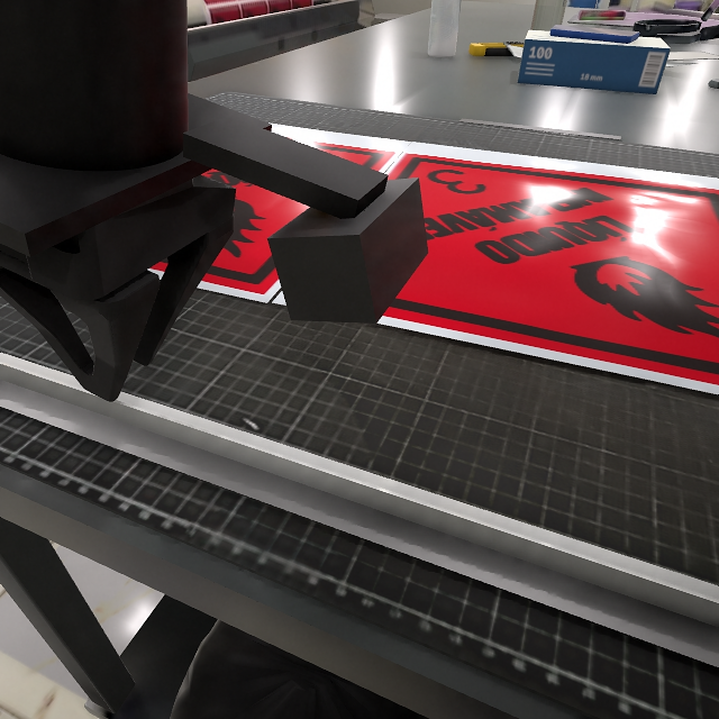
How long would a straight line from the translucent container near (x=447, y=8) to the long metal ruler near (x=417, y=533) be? around 1019 mm
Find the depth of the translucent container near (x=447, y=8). around 938 mm
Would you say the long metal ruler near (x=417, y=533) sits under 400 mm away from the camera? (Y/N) Y
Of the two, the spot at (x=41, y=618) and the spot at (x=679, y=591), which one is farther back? the spot at (x=41, y=618)
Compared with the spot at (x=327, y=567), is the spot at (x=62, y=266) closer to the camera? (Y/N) Y
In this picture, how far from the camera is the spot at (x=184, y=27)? around 139 mm
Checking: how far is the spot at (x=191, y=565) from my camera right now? around 188 mm
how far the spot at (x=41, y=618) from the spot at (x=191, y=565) around 622 mm
